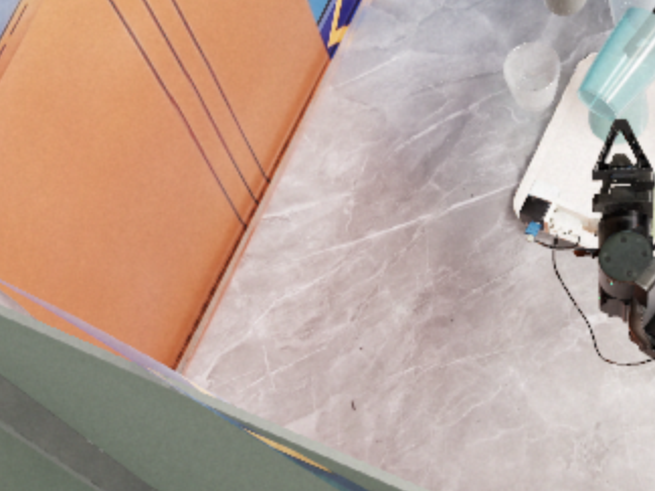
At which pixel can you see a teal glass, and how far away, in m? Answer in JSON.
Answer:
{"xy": [619, 61], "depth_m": 1.840}

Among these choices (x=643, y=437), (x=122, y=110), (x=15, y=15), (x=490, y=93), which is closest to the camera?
(x=15, y=15)

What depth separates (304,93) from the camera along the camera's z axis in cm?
224.4

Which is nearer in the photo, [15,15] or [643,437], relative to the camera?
[15,15]

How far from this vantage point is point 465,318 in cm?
208.8

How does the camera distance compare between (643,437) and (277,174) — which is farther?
(277,174)

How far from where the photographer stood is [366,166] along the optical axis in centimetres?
219.0

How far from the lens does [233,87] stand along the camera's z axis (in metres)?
2.005

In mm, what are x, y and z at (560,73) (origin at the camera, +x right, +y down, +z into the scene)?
(318, -233, 2188)

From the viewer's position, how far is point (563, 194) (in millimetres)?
2121

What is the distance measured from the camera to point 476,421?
6.683 ft

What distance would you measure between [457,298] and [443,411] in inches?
6.13

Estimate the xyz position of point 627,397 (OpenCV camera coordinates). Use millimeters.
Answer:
(383, 194, 2014)

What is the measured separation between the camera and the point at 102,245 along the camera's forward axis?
1.801m

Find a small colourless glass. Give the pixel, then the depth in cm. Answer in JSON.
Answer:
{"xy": [536, 67], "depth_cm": 217.1}

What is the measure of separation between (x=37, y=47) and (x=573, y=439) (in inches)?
34.62

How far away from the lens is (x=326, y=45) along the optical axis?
88.81 inches

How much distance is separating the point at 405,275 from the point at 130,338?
0.389m

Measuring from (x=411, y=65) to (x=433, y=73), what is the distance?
35 millimetres
